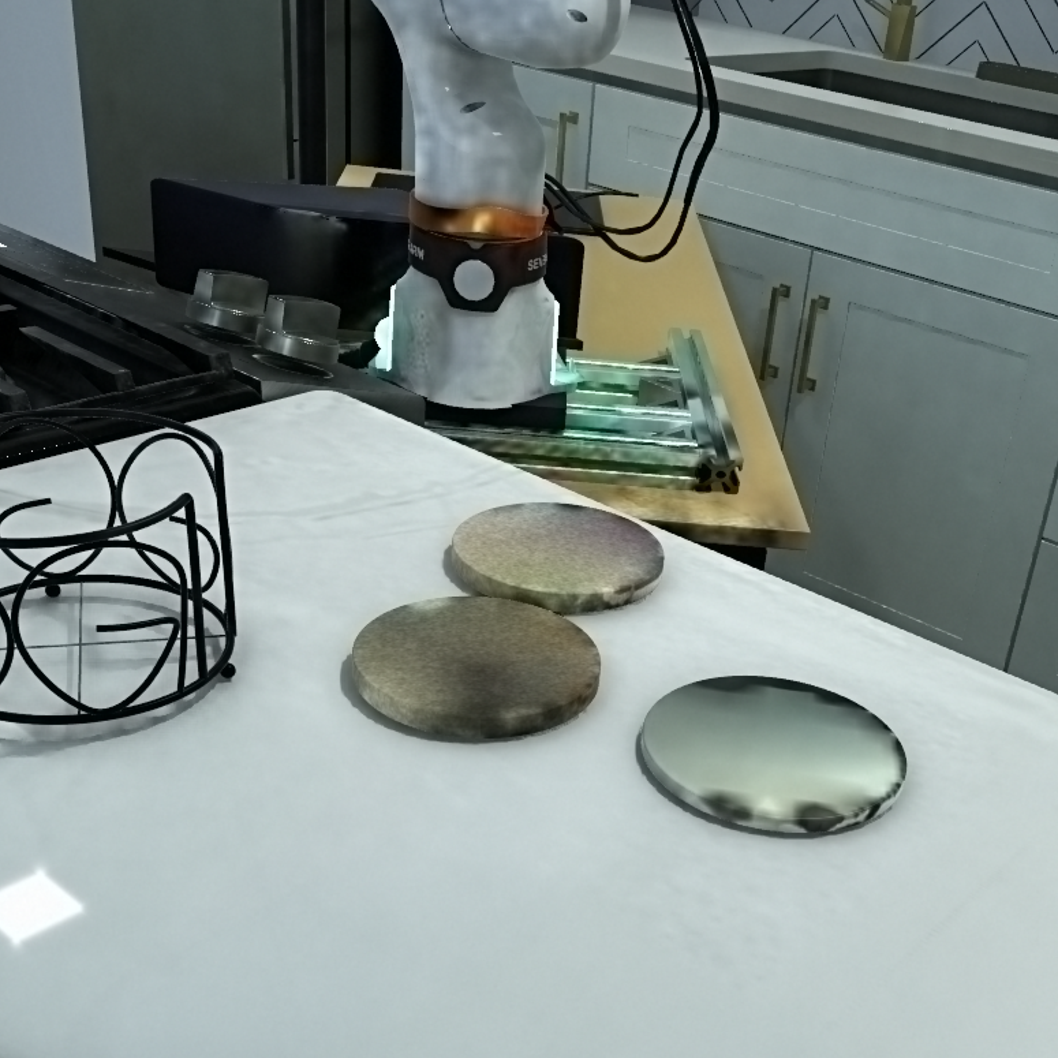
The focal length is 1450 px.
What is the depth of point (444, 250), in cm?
121.9
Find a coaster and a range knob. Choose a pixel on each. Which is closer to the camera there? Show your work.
Coaster: pixel (516, 691), depth ~ 56.0 cm
Range knob: pixel (299, 325), depth ~ 88.6 cm
Compare the depths: 56.0 < 88.6
Answer: coaster
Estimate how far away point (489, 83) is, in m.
1.204
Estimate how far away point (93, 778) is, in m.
0.502
